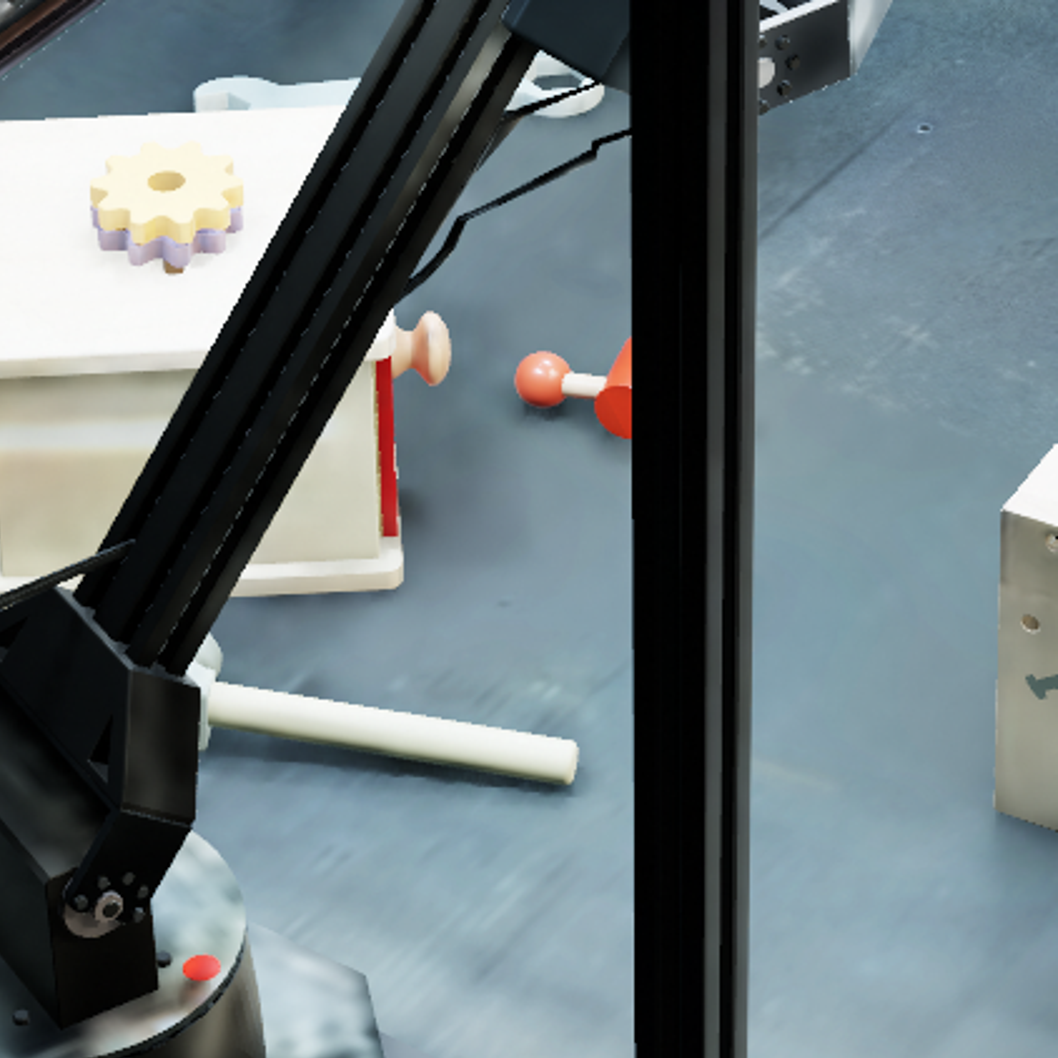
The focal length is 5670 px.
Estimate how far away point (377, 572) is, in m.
2.002
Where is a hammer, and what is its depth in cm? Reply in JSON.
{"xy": [349, 723], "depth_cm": 192.1}
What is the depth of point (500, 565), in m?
2.015
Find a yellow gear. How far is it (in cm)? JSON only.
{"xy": [181, 184], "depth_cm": 199.9}
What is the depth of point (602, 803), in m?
1.907
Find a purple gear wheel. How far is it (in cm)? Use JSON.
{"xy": [186, 251], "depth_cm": 197.9}
